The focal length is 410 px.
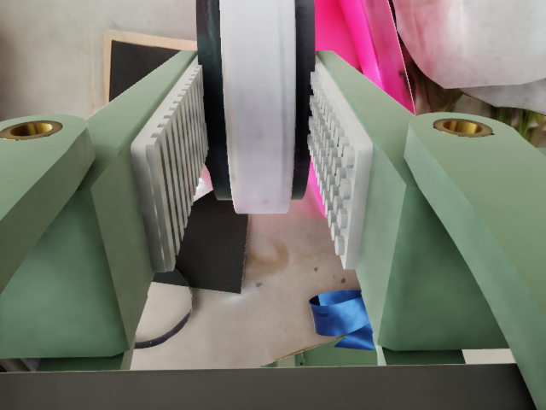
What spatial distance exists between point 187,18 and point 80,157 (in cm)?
27.8

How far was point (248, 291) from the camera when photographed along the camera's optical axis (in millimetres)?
328

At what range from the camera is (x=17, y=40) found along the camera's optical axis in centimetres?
29.3

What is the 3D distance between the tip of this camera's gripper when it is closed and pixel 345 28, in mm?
184

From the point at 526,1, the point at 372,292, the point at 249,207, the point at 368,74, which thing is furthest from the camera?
the point at 368,74

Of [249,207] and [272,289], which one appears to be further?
[272,289]

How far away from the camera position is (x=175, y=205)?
69 mm

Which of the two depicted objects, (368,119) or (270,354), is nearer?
(368,119)

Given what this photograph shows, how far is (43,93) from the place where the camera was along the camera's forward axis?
11.83 inches

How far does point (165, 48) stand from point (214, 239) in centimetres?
14.2

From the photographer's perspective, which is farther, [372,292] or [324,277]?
[324,277]

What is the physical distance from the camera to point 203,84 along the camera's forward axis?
101 millimetres

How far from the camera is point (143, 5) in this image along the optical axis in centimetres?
28.6

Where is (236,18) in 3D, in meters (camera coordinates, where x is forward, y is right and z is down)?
(0.095, -0.008, -0.043)

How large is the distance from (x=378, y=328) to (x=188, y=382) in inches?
1.44

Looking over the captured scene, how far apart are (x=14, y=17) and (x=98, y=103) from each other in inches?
3.16

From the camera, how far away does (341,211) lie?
0.063 metres

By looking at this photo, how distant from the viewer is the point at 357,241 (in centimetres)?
6.3

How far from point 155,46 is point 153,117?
0.825ft

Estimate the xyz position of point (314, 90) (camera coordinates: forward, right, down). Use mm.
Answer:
(94, 9, -26)

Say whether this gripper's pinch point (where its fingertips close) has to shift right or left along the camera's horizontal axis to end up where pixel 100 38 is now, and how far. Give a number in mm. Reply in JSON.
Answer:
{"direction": "left", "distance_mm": 118}

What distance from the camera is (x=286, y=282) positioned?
32.6cm

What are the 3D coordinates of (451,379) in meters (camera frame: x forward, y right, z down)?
(0.023, 0.010, 0.010)

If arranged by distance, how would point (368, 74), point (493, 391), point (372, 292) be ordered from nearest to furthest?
point (493, 391)
point (372, 292)
point (368, 74)

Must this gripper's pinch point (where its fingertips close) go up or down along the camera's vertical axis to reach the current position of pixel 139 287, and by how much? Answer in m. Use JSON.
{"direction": "down", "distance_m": 0.042}

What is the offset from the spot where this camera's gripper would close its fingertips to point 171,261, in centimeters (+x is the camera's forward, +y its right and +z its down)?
(-5.1, -1.2, 4.0)

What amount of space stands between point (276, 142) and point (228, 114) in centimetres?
1.4
